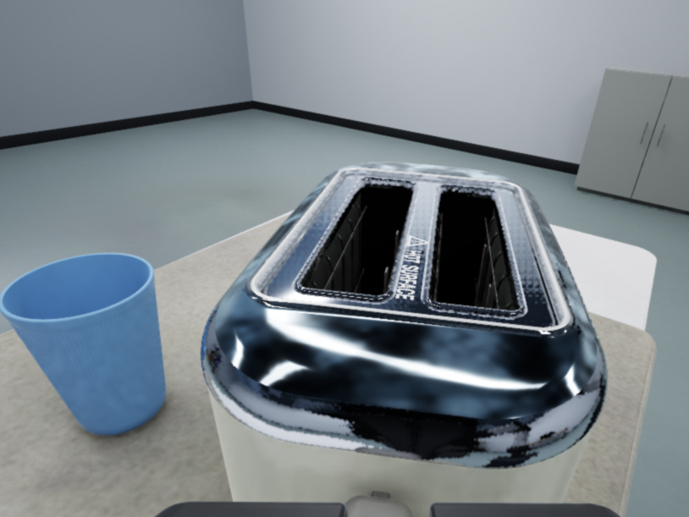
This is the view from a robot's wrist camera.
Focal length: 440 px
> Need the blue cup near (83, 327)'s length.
12.4 cm
